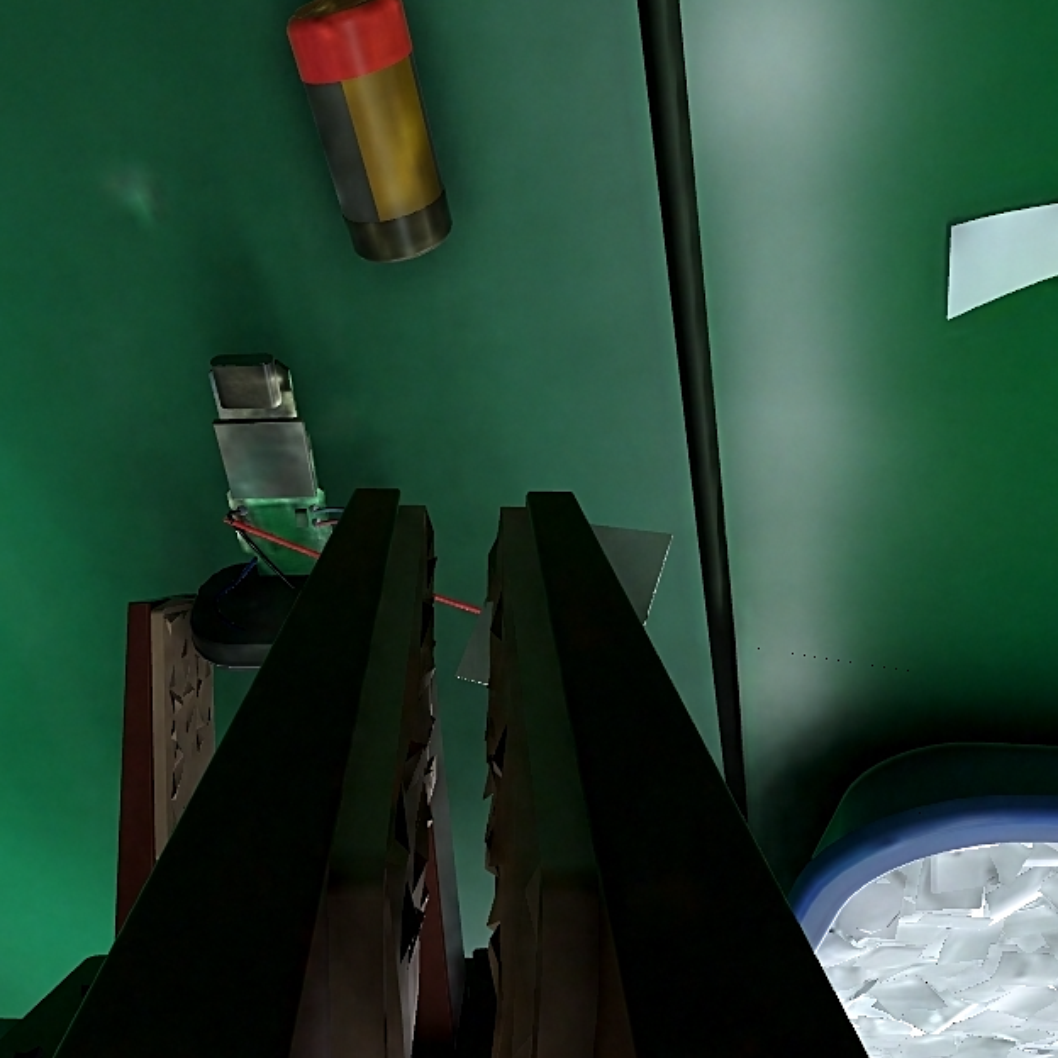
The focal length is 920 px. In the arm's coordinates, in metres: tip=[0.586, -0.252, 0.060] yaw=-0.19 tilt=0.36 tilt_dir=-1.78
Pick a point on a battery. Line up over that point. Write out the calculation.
Battery: pixel (339, 61)
Going straight down, the gripper lands at: (471, 183)
Gap right in the image ≈ -0.017 m
Gap up in the image ≈ 0.022 m
Image right, in the arm's axes = (cos(yaw), sin(yaw)) = (cos(-0.19), sin(-0.19)) = (0.982, -0.189)
Image up, in the arm's axes = (-sin(yaw), cos(yaw)) = (0.189, 0.982)
Move = gap right · image right + gap up · image up = -0.017 · (0.982, -0.189) + 0.022 · (0.189, 0.982) = (-0.013, 0.025) m
Target = tip + move = (0.586, -0.252) + (-0.013, 0.025) = (0.573, -0.227) m
Distance to move = √((-0.013)² + 0.025²) = 0.028 m
Already lined up (within 0.02 m)? 0.028 ≥ 0.02, so no
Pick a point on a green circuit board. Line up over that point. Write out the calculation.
Green circuit board: pixel (243, 392)
Going straight down, the gripper lands at: (471, 183)
Gap right in the image ≈ -0.032 m
Gap up in the image ≈ -0.017 m
Image right, in the arm's axes = (cos(yaw), sin(yaw)) = (cos(-0.19), sin(-0.19)) = (0.982, -0.189)
Image up, in the arm's axes = (-sin(yaw), cos(yaw)) = (0.189, 0.982)
Move = gap right · image right + gap up · image up = -0.032 · (0.982, -0.189) + (-0.017) · (0.189, 0.982) = (-0.035, -0.011) m
Target = tip + move = (0.586, -0.252) + (-0.035, -0.011) = (0.551, -0.263) m
Distance to move = √((-0.035)² + (-0.011)²) = 0.037 m
Already lined up (within 0.02 m)? 0.037 ≥ 0.02, so no
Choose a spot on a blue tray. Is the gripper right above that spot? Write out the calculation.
Blue tray: pixel (1021, 807)
Going straight down, the gripper lands at: (471, 183)
Gap right in the image ≈ 0.112 m
Gap up in the image ≈ -0.113 m
Image right, in the arm's axes = (cos(yaw), sin(yaw)) = (cos(-0.19), sin(-0.19)) = (0.982, -0.189)
Image up, in the arm's axes = (-sin(yaw), cos(yaw)) = (0.189, 0.982)
Move = gap right · image right + gap up · image up = 0.112 · (0.982, -0.189) + (-0.113) · (0.189, 0.982) = (0.089, -0.132) m
Target = tip + move = (0.586, -0.252) + (0.089, -0.132) = (0.675, -0.384) m
Distance to move = √(0.089² + (-0.132)²) = 0.159 m
Lined up (within 0.02 m)? 0.159 ≥ 0.02, so no
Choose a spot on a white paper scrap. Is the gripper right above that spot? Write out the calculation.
White paper scrap: pixel (1006, 253)
Going straight down, the gripper lands at: (471, 183)
Gap right in the image ≈ 0.084 m
Gap up in the image ≈ -0.010 m
Image right, in the arm's axes = (cos(yaw), sin(yaw)) = (cos(-0.19), sin(-0.19)) = (0.982, -0.189)
Image up, in the arm's axes = (-sin(yaw), cos(yaw)) = (0.189, 0.982)
Move = gap right · image right + gap up · image up = 0.084 · (0.982, -0.189) + (-0.010) · (0.189, 0.982) = (0.081, -0.026) m
Target = tip + move = (0.586, -0.252) + (0.081, -0.026) = (0.667, -0.278) m
Distance to move = √(0.081² + (-0.026)²) = 0.085 m
Lined up (within 0.02 m)? 0.085 ≥ 0.02, so no
